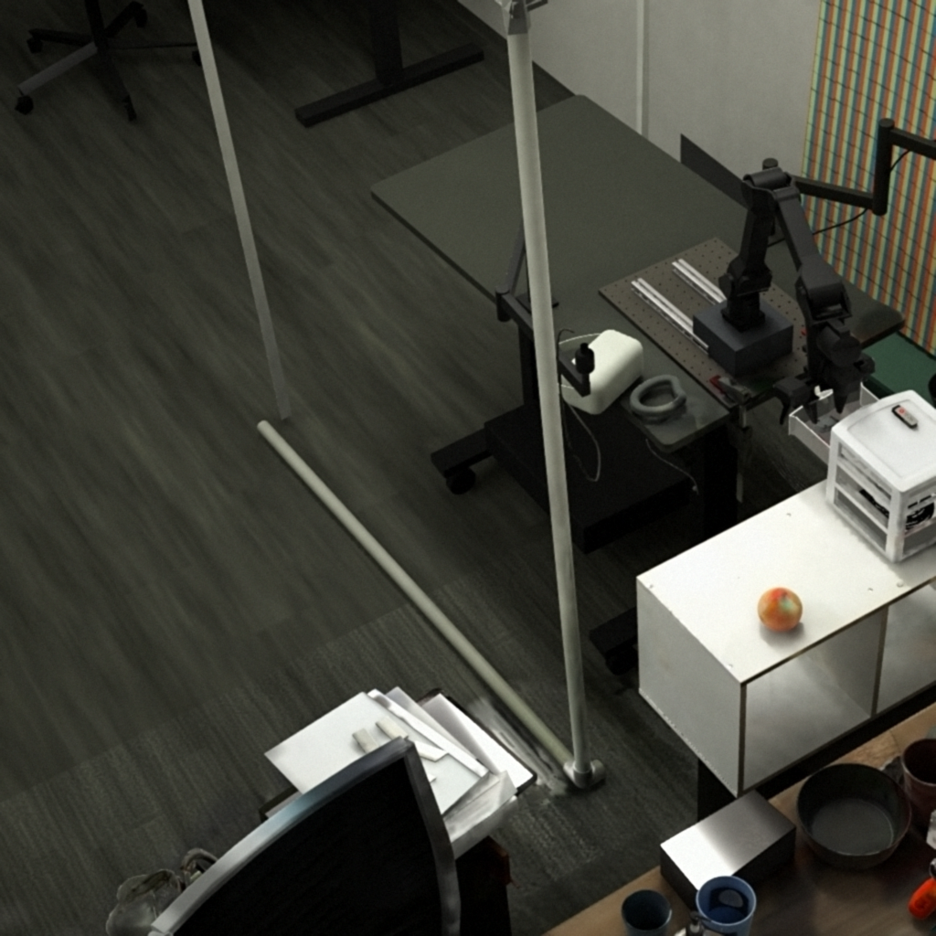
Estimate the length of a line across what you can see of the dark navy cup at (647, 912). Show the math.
Real size ≈ 7.4 cm
Edge pixels: (621, 912), (671, 912)
Apparent size = 671 - 621 = 50 px
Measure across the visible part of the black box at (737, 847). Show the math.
Real size ≈ 20.7 cm
Edge pixels: (671, 887), (786, 818)
Apparent size = √((786 - 671)² + (887 - 818)²) = 134 px
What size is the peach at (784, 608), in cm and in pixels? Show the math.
Real size ≈ 7.5 cm
Edge pixels: (756, 608), (802, 608)
Apparent size = 802 - 756 = 46 px
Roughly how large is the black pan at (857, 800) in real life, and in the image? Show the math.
Real size ≈ 17.6 cm
Edge pixels: (813, 774), (892, 852)
Apparent size = √((892 - 813)² + (852 - 774)²) = 111 px
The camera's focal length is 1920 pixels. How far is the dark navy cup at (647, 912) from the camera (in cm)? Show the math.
Depth = focal length × real size / apparent size = 1920 × 7.4 / 50 = 284.2 cm
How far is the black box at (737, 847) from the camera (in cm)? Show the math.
Depth = focal length × real size / apparent size = 1920 × 20.7 / 134 = 296.6 cm
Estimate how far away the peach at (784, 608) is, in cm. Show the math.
Depth = focal length × real size / apparent size = 1920 × 7.5 / 46 = 313.0 cm
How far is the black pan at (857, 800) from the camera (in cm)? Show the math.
Depth = focal length × real size / apparent size = 1920 × 17.6 / 111 = 304.4 cm
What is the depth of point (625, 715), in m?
4.185
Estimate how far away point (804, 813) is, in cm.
300.3
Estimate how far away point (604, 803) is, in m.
4.020
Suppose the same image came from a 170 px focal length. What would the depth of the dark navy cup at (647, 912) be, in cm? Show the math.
Depth = focal length × real size / apparent size = 170 × 7.4 / 50 = 25.2 cm
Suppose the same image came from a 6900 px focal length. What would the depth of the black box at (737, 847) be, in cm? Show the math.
Depth = focal length × real size / apparent size = 6900 × 20.7 / 134 = 1065.9 cm
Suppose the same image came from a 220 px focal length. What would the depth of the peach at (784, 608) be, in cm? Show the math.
Depth = focal length × real size / apparent size = 220 × 7.5 / 46 = 35.9 cm
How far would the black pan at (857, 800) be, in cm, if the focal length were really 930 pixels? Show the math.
Depth = focal length × real size / apparent size = 930 × 17.6 / 111 = 147.5 cm
